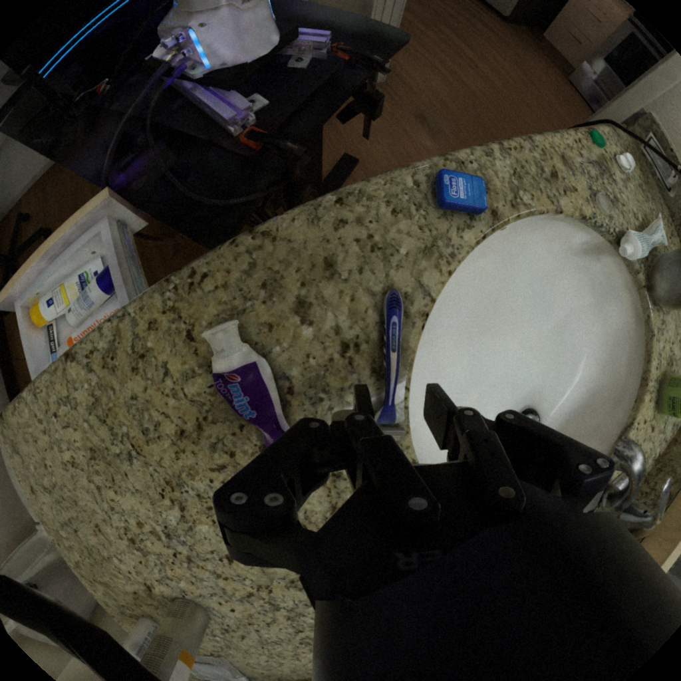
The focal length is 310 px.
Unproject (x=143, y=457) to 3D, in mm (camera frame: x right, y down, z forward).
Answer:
(-195, 115, 244)

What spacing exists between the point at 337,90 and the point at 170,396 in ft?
1.615

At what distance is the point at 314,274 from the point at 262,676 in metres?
0.568

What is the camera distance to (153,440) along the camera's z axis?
0.245 m

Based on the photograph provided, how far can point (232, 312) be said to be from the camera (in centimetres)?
25.1

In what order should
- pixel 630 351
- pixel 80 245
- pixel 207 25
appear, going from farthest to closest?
pixel 630 351 > pixel 80 245 > pixel 207 25

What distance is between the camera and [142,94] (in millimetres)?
283

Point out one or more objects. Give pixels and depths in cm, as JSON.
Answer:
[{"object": "blue razor", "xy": [394, 339], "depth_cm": 24.3}, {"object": "power cord", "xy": [590, 123], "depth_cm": 32.5}, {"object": "blue floss box", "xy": [465, 185], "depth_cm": 24.8}]

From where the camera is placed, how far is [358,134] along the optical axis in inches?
43.30

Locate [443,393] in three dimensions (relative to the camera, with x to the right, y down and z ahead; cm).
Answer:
(5.3, 2.7, 14.9)

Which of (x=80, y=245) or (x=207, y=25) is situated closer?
(x=207, y=25)

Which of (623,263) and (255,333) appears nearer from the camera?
(255,333)

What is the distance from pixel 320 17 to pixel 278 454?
2.487 feet

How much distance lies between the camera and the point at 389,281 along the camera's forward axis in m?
0.259

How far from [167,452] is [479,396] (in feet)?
1.332

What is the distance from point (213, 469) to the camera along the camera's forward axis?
0.815 feet

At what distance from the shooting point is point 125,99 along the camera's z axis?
1.115 feet

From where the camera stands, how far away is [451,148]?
1125mm
